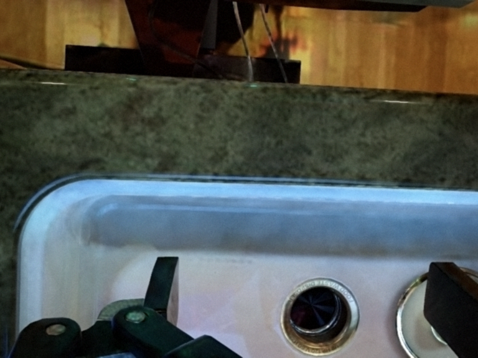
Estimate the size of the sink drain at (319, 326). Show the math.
Actual span ≈ 11.4 cm
Edge pixels: (319, 277), (319, 355)
Span in pixels = 355 - 277 = 78 px
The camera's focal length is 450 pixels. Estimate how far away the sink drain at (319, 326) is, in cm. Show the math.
Distance = focal length × actual span / span in pixels = 450 × 11.4 / 78 = 65.8 cm
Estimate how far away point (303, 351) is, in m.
0.655
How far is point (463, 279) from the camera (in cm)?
14.1
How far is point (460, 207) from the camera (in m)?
0.628
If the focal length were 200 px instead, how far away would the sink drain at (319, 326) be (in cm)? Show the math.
Distance = focal length × actual span / span in pixels = 200 × 11.4 / 78 = 29.2 cm
